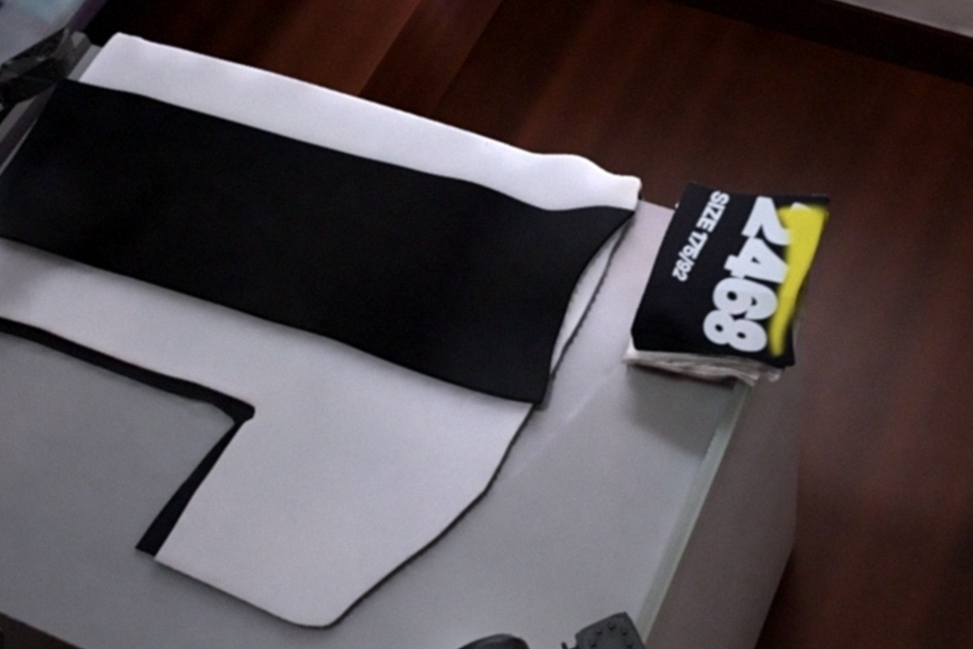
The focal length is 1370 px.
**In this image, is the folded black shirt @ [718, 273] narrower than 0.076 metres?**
No

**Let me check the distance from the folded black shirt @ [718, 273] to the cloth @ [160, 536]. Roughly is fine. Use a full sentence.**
The estimated distance from the cloth @ [160, 536] to the folded black shirt @ [718, 273] is 0.54 metres.

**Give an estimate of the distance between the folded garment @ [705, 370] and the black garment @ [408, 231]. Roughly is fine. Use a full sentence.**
The segment joining the folded garment @ [705, 370] and the black garment @ [408, 231] has a length of 0.32 metres.

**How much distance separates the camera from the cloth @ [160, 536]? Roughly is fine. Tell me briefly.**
The cloth @ [160, 536] sits 1.20 metres from the camera.

